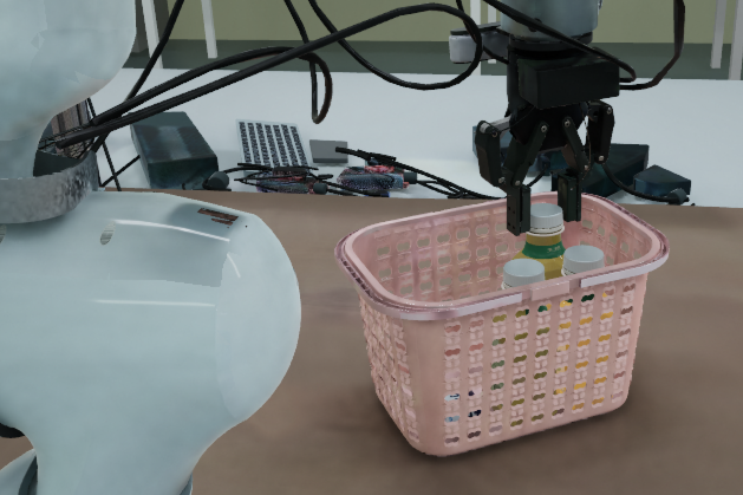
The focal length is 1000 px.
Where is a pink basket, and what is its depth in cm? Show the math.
Location: (458, 356)
Edge pixels: (368, 352), (647, 276)
Size in pixels = √((647 − 368)² + (352 − 276)²) = 289 px
True size ≈ 27.0 cm
Depth = focal length × true size ÷ size in pixels = 1000 × 27.0 ÷ 289 = 93.4 cm
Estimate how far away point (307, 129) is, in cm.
188.8
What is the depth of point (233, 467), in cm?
93.1
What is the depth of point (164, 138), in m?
1.690
